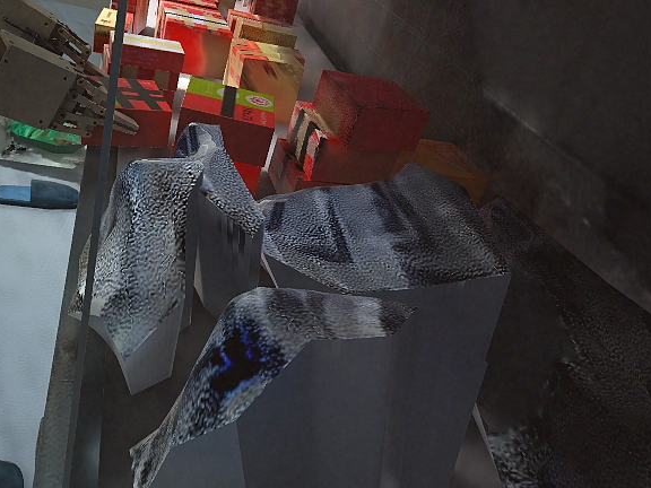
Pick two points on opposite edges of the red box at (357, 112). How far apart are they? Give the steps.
Real size ≈ 15.4 cm
Edges: (312, 105), (425, 124)
Size in pixels = √((425 - 312)² + (124 - 105)²) = 115 px
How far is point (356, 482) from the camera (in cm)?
35.2
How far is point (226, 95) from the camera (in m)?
0.781
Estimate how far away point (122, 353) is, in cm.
42.4
